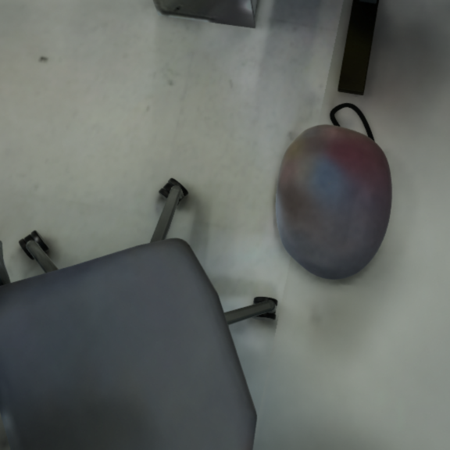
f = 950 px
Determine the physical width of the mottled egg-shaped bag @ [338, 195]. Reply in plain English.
Approximately 0.30 metres.
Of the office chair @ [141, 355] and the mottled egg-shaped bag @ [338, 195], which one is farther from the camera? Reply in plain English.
The mottled egg-shaped bag sits farther back.
